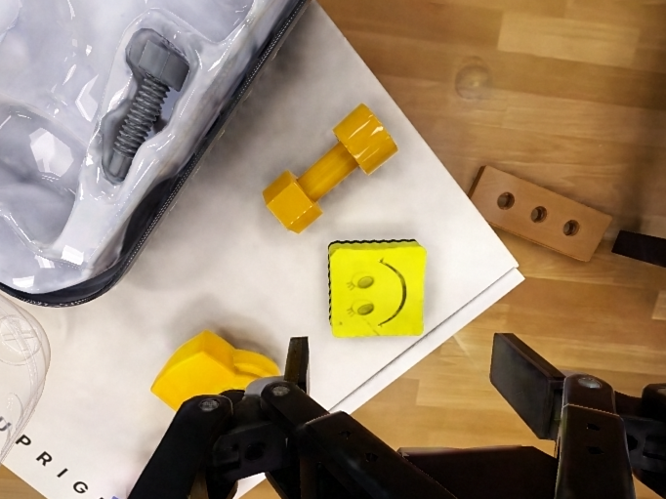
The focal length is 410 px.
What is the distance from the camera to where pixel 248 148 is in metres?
0.221

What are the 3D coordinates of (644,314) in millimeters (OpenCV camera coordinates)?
(279, 60, 372)

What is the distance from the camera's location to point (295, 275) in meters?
0.234

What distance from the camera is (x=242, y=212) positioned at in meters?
0.225

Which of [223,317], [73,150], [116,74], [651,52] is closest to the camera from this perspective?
[116,74]

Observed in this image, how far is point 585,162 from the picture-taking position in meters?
0.342

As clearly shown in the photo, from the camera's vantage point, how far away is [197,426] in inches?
3.74

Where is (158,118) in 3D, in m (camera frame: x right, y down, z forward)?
(-0.073, -0.054, 0.172)

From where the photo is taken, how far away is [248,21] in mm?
156

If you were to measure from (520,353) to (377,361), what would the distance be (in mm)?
117

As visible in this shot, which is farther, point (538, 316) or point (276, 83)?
point (538, 316)

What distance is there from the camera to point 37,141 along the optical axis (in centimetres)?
19.7

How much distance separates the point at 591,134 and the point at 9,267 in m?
0.397

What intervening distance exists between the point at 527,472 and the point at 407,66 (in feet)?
0.984

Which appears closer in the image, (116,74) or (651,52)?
(116,74)

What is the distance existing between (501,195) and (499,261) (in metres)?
0.126

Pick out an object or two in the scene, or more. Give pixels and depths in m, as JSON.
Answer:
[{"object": "yellow toy bolt", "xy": [280, 195], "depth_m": 0.198}, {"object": "brown wooden strip", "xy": [548, 229], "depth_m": 0.340}, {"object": "gray toy screw", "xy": [168, 64], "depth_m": 0.154}]

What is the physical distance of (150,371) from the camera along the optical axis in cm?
23.9
